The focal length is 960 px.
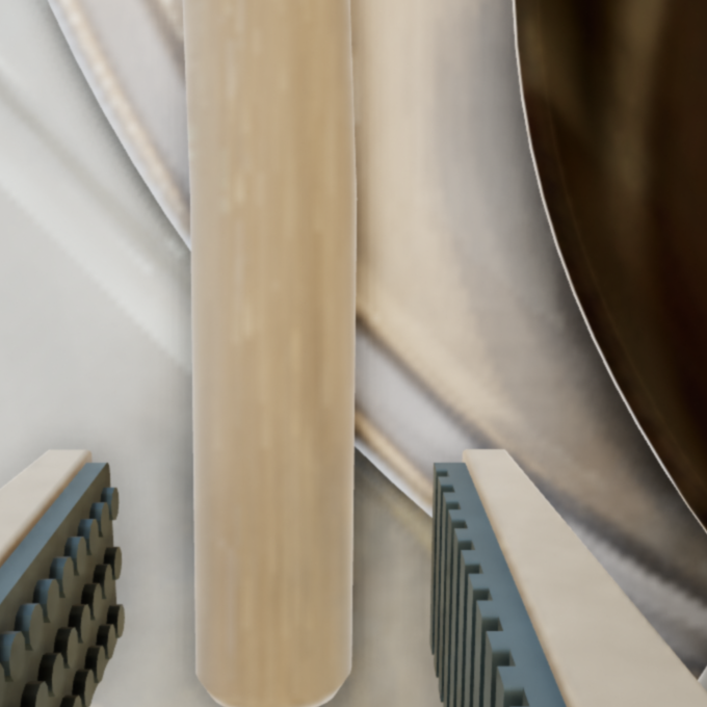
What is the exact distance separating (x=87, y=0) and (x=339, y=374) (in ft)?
0.183

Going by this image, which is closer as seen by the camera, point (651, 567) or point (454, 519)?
point (454, 519)

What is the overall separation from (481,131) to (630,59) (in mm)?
21

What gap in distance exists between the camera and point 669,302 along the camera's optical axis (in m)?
0.107

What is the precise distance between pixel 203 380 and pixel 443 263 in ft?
0.125

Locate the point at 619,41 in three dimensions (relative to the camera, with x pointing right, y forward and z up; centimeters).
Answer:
(2.9, 10.6, 3.4)

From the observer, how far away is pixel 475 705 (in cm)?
6.4

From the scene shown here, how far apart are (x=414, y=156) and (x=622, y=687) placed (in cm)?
8.2

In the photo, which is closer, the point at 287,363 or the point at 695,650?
the point at 287,363

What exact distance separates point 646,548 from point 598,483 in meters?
0.010

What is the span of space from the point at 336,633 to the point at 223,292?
0.038m

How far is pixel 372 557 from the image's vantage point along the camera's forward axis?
0.410 ft

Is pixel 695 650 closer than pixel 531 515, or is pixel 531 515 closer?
pixel 531 515

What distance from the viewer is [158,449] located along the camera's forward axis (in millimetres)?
124

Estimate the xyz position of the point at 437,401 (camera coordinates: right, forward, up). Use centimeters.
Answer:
(1.1, 12.2, -0.6)

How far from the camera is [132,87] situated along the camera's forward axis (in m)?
0.115

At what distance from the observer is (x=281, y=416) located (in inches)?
3.78

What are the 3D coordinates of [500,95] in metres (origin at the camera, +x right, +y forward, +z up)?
(0.018, 0.121, 0.032)

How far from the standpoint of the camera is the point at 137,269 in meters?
0.123

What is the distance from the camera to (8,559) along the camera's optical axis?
70 millimetres

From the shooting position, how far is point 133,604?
125 millimetres
